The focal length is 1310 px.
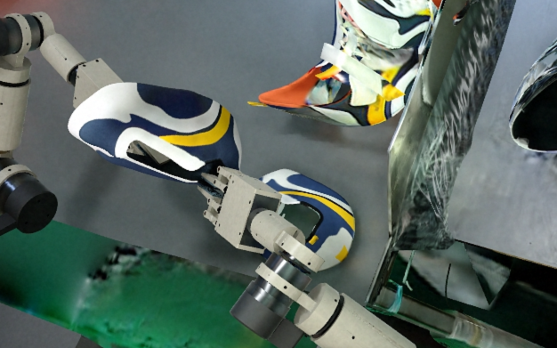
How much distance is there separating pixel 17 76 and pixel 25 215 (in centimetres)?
21.4

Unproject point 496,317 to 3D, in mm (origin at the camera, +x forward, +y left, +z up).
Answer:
(2429, -405, -266)

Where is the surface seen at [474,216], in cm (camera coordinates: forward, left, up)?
(184.0, -27.5, -6.0)

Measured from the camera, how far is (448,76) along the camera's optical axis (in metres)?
1.91

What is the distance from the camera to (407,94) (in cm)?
183.5

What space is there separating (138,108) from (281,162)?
38.2 centimetres

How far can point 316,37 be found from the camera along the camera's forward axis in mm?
2117

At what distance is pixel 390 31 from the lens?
181.3 centimetres

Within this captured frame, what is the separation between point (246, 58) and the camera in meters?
2.20

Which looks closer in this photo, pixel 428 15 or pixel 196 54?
pixel 428 15

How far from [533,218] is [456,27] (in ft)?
1.03

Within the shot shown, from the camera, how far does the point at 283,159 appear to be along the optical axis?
2083mm

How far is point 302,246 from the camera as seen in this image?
154.0 centimetres

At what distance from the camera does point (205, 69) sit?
7.369ft

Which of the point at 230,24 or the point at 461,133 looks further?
the point at 230,24

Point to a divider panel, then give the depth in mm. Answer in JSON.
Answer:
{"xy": [432, 62], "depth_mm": 1863}

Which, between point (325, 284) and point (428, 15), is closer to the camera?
point (325, 284)

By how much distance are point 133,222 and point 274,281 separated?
0.75 m
